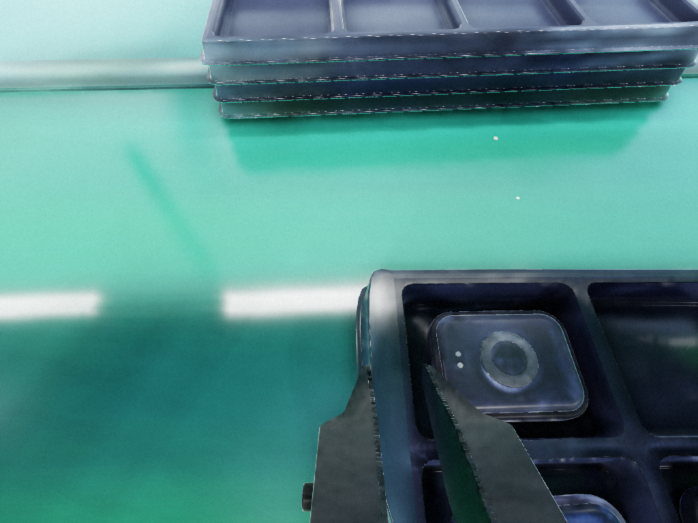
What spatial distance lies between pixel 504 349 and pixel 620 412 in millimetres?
39

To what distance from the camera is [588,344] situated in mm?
130

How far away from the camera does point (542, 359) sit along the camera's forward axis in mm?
127

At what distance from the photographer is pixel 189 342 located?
150 millimetres

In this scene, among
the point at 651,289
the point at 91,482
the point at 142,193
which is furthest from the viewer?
the point at 142,193

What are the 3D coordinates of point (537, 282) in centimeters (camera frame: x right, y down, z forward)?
(7.4, 0.8, 14.1)

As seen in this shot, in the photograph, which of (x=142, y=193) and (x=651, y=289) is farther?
(x=142, y=193)

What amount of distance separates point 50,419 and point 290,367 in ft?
0.30

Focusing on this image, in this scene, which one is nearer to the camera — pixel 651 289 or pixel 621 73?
pixel 651 289

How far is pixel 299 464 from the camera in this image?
12.7 cm

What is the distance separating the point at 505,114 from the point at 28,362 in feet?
0.92

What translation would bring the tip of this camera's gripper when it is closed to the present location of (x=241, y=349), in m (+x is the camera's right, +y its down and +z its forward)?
(-0.060, 0.001, 0.031)

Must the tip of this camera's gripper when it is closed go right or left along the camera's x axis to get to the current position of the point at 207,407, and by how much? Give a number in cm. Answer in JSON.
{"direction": "left", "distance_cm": 6.9}

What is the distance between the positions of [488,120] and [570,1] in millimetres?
78

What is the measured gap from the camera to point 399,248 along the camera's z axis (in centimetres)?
17.5

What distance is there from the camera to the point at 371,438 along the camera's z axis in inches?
3.04

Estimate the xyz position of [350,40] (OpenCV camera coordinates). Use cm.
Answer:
(0.1, -11.7, 19.0)

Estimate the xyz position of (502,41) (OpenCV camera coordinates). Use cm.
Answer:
(8.4, -12.0, 19.6)

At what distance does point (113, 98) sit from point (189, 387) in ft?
0.68

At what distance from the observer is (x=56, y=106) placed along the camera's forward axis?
0.23 metres

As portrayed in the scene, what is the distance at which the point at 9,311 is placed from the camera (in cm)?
15.7

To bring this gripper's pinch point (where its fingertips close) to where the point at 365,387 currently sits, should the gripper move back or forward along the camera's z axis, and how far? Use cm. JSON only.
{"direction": "back", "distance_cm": 1.9}

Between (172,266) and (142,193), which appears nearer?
(172,266)

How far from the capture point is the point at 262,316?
0.514ft

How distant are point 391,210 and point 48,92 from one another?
0.801ft

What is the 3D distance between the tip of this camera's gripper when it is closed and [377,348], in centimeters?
1.1

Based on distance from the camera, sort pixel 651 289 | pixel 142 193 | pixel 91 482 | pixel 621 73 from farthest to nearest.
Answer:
pixel 621 73 > pixel 142 193 > pixel 651 289 > pixel 91 482
